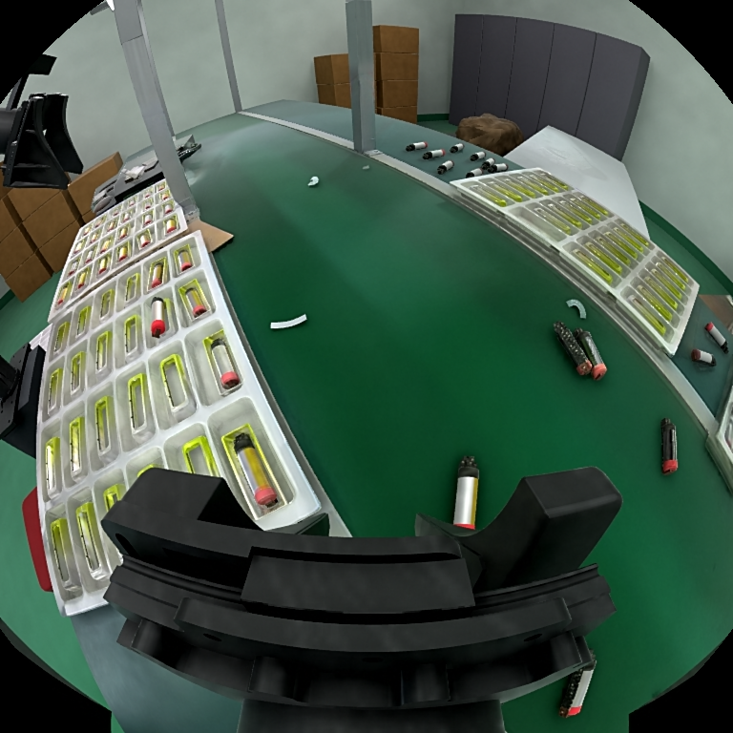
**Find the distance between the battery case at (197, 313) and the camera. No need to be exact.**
About 32 centimetres

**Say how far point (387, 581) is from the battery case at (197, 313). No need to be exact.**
About 36 centimetres

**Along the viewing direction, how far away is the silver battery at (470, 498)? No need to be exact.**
About 21 centimetres

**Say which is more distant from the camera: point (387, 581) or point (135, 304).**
Point (135, 304)

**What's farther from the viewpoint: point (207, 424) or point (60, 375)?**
Point (60, 375)

